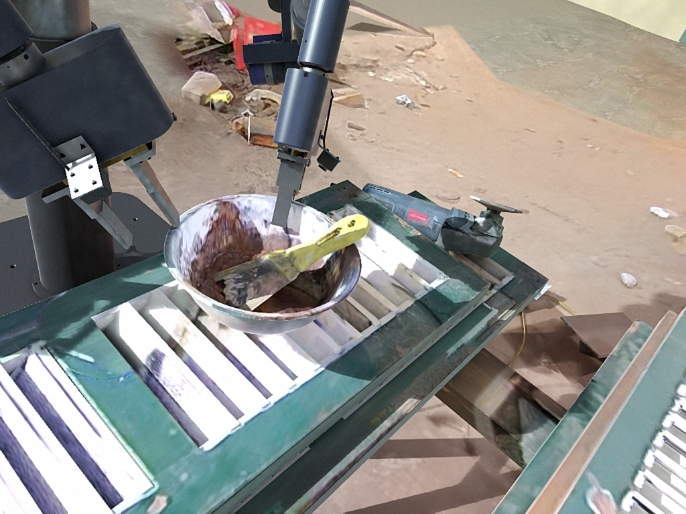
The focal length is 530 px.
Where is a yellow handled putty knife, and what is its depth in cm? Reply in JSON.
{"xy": [285, 267], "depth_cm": 61.0}
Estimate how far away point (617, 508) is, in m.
0.597
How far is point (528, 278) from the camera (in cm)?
96.8
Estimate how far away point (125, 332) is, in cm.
63.2
